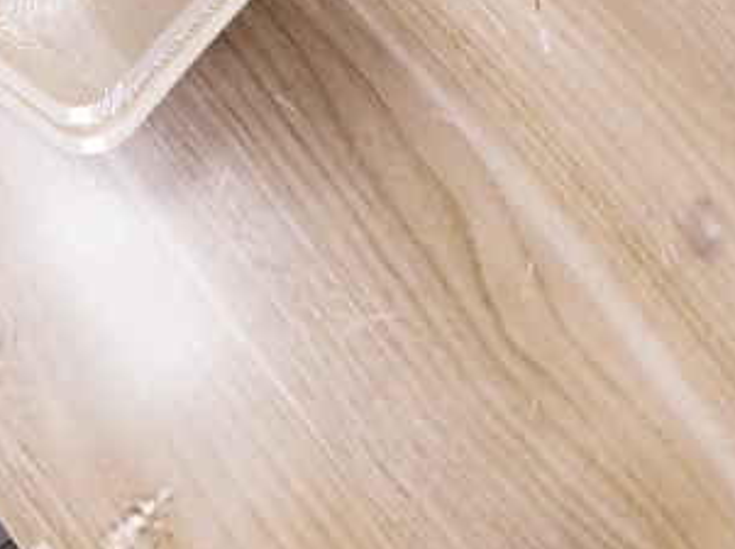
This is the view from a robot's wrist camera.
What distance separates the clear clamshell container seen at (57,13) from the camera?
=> 19.1 centimeters
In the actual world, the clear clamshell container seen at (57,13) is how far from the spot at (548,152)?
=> 17.4 centimeters
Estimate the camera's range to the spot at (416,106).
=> 28.3 centimeters
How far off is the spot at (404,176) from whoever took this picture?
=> 27.8 centimeters
